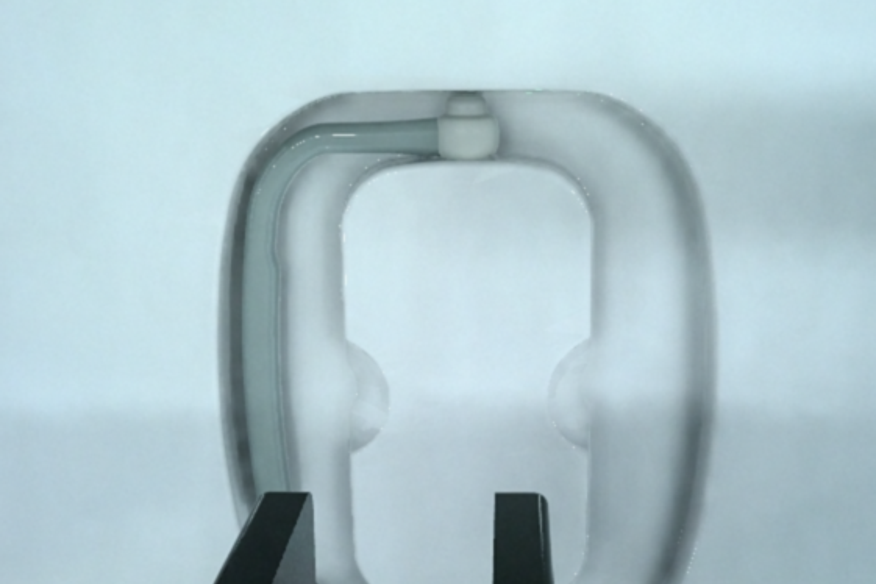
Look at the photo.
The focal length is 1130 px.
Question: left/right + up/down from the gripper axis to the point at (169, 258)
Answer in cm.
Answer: Shift 5.3 centimeters left and 2.9 centimeters up.

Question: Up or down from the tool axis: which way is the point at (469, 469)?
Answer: You'd move down.

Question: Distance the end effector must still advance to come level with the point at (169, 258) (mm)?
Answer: Estimated 70 millimeters.

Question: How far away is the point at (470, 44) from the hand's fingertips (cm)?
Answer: My estimate: 9.9 centimeters.

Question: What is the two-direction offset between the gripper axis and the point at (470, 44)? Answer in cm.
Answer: The gripper should go 0.7 centimeters right and 7.0 centimeters up.

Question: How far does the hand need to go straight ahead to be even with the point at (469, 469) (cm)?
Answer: Around 7.2 centimeters forward.

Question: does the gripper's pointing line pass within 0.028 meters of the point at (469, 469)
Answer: Yes.

